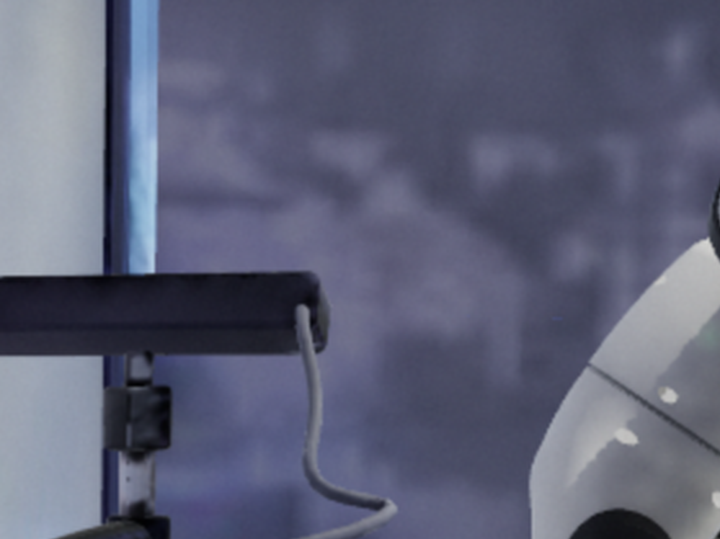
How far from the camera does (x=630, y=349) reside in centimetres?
108.2

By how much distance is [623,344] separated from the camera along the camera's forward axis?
1089 mm

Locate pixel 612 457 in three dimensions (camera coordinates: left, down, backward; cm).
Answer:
(-13.3, 9.9, -105.9)

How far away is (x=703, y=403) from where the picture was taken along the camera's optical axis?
3.473ft

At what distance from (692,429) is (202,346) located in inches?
11.18

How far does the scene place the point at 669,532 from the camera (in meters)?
1.048

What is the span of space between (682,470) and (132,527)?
31.8 centimetres

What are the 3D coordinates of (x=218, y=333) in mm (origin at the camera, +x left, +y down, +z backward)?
(66, 30, -916)

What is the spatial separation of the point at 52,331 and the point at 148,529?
0.105m

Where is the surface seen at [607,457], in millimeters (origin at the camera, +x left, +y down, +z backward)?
(-130, 99, -1059)

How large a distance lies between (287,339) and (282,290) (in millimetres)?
23

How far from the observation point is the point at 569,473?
1.066 meters

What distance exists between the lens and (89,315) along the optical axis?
0.924 m

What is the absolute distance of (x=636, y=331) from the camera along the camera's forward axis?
1087mm

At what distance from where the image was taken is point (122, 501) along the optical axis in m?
0.914

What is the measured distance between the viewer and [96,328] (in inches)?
36.29
